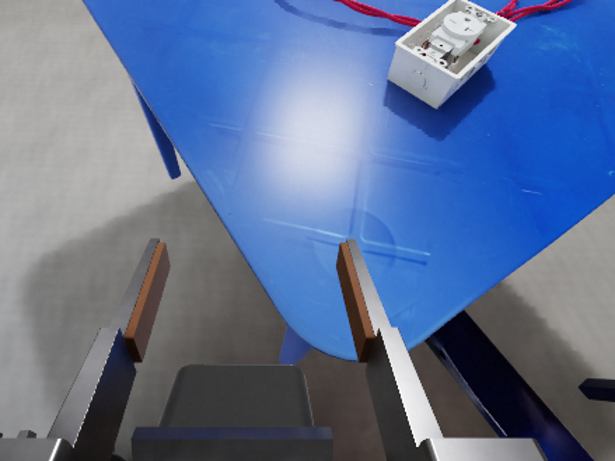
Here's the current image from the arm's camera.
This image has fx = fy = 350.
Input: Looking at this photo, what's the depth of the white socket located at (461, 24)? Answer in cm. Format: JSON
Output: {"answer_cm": 34.2}
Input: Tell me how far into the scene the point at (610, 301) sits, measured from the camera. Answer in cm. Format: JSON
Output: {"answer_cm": 116.2}
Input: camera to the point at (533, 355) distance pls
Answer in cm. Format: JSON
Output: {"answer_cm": 106.5}
